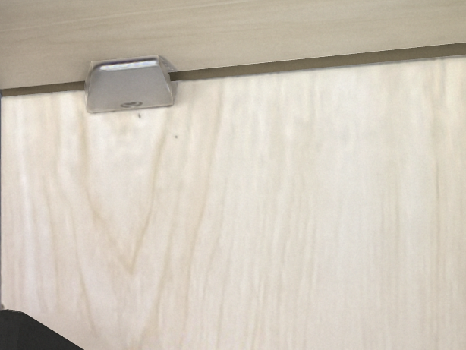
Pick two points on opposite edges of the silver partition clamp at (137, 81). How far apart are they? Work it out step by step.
Actual span ≈ 4.5 cm
Edges: (84, 87), (169, 79)
Span in pixels = √((169 − 84)² + (87 − 79)²) = 85 px
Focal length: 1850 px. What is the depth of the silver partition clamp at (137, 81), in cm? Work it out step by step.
Depth = focal length × actual span / span in pixels = 1850 × 4.5 / 85 = 97.9 cm
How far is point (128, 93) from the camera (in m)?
0.96
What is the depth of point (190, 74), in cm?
98.6
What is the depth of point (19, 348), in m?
0.76
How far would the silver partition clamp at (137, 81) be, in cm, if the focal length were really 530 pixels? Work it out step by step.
Depth = focal length × actual span / span in pixels = 530 × 4.5 / 85 = 28.1 cm
